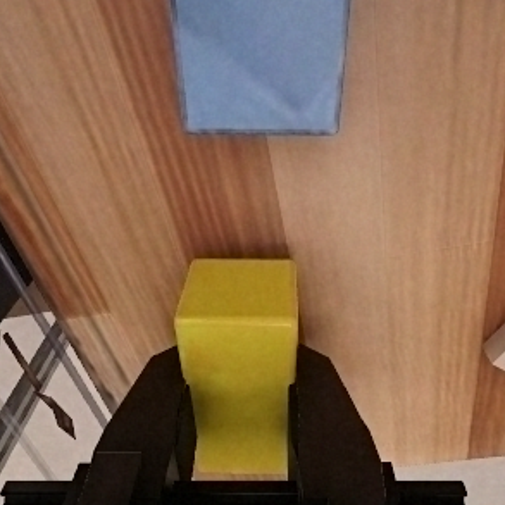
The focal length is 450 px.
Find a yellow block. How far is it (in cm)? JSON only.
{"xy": [242, 314], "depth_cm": 10.4}
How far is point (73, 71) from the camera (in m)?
0.106
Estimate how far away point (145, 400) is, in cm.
10.8
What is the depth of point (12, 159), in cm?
11.9
